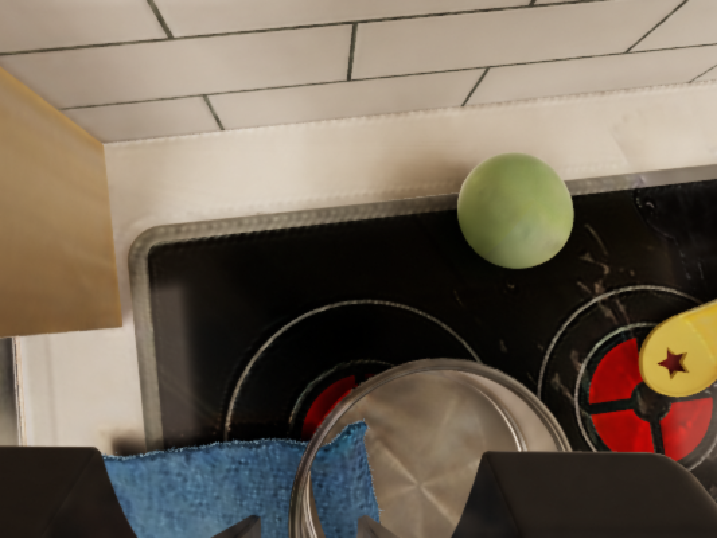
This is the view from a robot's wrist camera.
The green ball at pixel x=494, y=203 sits 177 millimeters from the camera.
Comparing the spot at pixel x=367, y=18 and the spot at pixel x=149, y=223, the smaller distance from the camera belongs to the spot at pixel x=367, y=18.
The range from the camera to the spot at pixel x=293, y=66 is 167 millimeters.
The distance between the lens and the spot at pixel x=195, y=120 is 200 millimeters.
The segment joining the spot at pixel x=293, y=66 and the spot at pixel x=149, y=223 has a length of 88 millimeters.
The front-to-back separation from the spot at pixel x=69, y=86 back to the spot at pixel x=394, y=271 is 50 millimeters.
The spot at pixel x=141, y=0 is at a depth of 124 millimeters.
